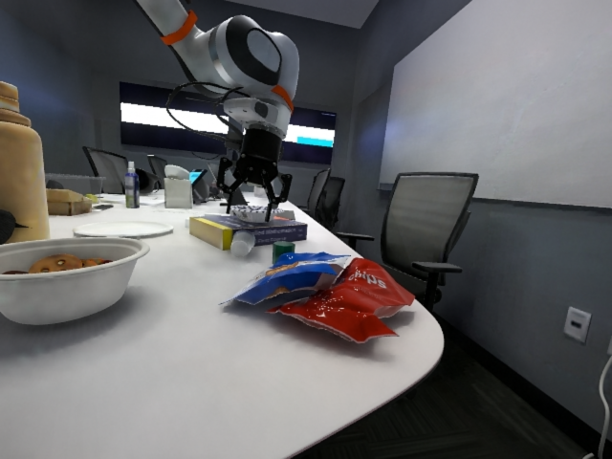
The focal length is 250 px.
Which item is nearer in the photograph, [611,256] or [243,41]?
[243,41]

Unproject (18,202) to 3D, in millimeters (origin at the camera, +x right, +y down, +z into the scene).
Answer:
(-457, -43, 406)

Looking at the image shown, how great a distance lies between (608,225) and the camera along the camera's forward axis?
955 mm

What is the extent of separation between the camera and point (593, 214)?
99.9 cm

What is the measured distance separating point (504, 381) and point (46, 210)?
1897mm

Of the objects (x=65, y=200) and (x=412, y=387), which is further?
(x=65, y=200)

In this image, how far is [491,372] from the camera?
1.388m

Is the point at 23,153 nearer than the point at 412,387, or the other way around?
the point at 412,387

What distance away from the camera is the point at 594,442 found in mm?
963

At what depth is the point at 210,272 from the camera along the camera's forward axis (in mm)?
403

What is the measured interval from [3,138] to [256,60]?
1.310 feet

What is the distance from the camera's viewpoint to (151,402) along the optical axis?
0.165 meters

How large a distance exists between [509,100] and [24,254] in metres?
1.873

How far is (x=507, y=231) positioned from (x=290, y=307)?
152.2 cm

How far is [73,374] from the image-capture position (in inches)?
7.19

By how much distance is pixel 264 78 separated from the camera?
0.438 metres

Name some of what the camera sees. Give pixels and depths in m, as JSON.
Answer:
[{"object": "white plate", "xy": [122, 229], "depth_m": 0.649}, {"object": "box-shaped container", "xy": [178, 185], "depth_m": 1.127}, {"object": "blue snack bag", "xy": [310, 269], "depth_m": 0.259}, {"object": "small white cup", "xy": [241, 250], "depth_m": 0.485}, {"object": "red chips bag", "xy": [360, 315], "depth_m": 0.237}]

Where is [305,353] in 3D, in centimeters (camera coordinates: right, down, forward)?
(0.0, 11.0, 22.6)
